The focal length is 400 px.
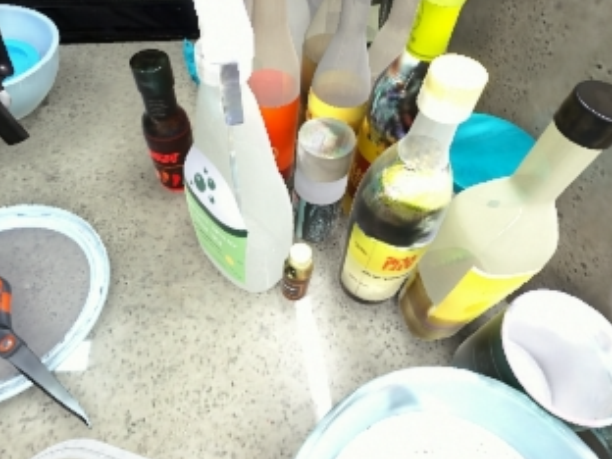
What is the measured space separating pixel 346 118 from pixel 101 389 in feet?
1.005

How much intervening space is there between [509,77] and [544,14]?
60 mm

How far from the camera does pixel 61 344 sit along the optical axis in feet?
1.144

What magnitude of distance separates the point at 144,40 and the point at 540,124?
563 mm

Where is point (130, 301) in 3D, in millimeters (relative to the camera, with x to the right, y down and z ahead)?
(-164, 64, 385)

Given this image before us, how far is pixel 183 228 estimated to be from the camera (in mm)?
430

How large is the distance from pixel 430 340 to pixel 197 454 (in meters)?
0.218

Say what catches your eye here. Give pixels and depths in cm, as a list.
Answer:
- clear spray bottle [222,210]: 29.7 cm
- lid [75,285]: 38.4 cm
- dark green mug [589,395]: 31.1 cm
- soy sauce bottle [410,195]: 25.6 cm
- light blue bowl [546,444]: 27.5 cm

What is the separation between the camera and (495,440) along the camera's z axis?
11.61 inches

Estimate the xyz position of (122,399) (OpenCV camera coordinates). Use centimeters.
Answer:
(-14.9, 13.5, 34.2)

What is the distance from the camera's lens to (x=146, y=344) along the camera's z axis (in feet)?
1.200

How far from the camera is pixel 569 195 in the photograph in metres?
0.312

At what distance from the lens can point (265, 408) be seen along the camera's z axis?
0.346m

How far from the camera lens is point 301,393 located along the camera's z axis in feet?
1.161

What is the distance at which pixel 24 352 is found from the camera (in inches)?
13.20
